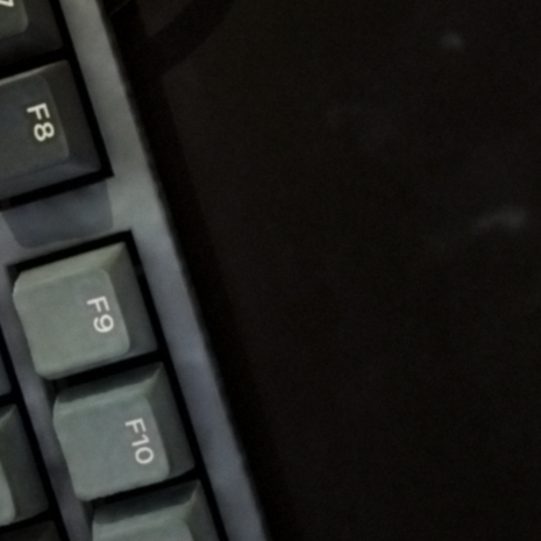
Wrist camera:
Is the surface at <370, 525> nearer the camera than the surface at <152, 397>, or is it the reverse?

the surface at <152, 397>

Along the viewing direction, how far away is the surface at <263, 318>?

0.243 meters

Quick sanity check: the surface at <411, 397> more than 0.35 meters out from the camera? (yes/no)

no

